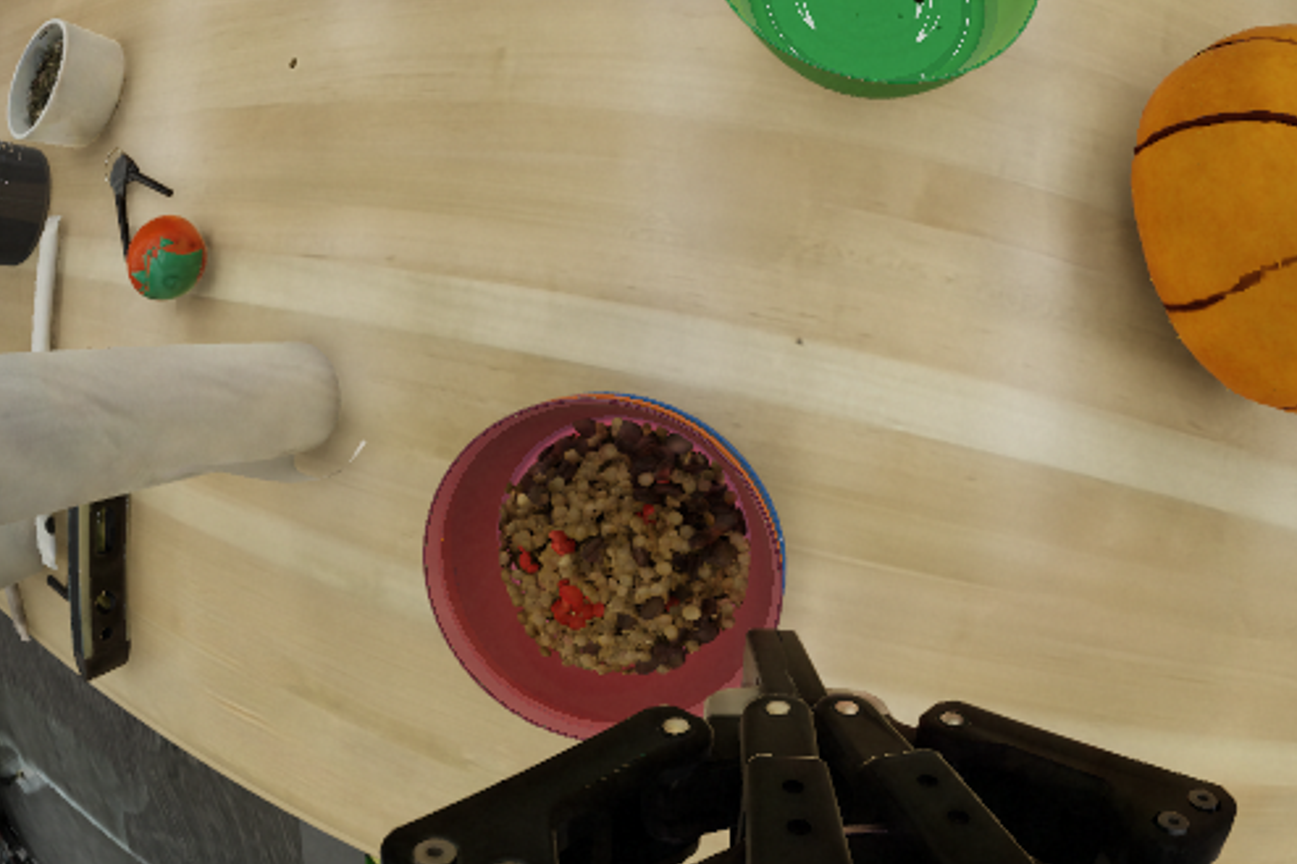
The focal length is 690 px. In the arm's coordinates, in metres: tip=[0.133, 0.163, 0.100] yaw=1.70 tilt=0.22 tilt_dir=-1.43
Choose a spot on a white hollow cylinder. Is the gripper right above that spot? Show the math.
White hollow cylinder: at (140, 421)
Where the gripper would land: (775, 589)
Offset right in the picture: about -0.201 m
Offset up in the picture: about 0.046 m
Picture right, in the arm's axes = (cos(yaw), sin(yaw)) = (cos(1.70), sin(1.70)) = (-0.129, 0.992)
Picture up, in the arm's axes = (-sin(yaw), cos(yaw)) = (-0.992, -0.129)
Move = offset right * picture right + offset up * picture up = -0.201 * (-0.129, 0.992) + 0.046 * (-0.992, -0.129) = (-0.020, -0.205) m
Target = tip + move = (0.133, 0.163) + (-0.020, -0.205) = (0.113, -0.042) m
Length of the move = sqrt((-0.020)^2 + (-0.205)^2) = 0.206 m
Lined up (within 0.02 m)? 0.206 >= 0.02, so no
